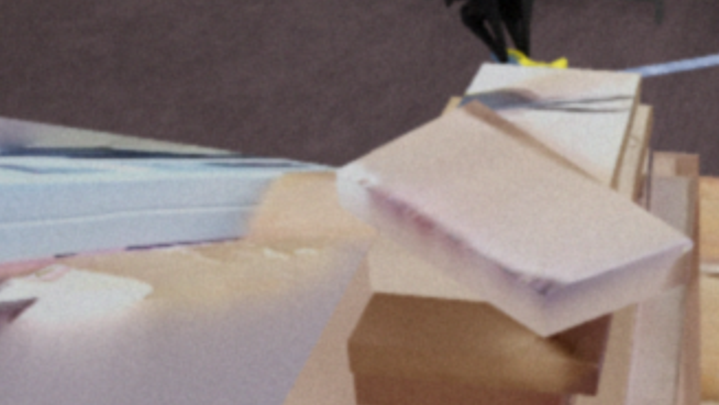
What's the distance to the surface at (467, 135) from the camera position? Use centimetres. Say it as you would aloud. one hundred one centimetres
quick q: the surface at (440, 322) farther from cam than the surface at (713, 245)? no
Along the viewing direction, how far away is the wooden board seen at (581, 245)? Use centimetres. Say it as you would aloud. eighty-four centimetres
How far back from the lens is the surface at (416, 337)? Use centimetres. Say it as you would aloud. eighty-seven centimetres
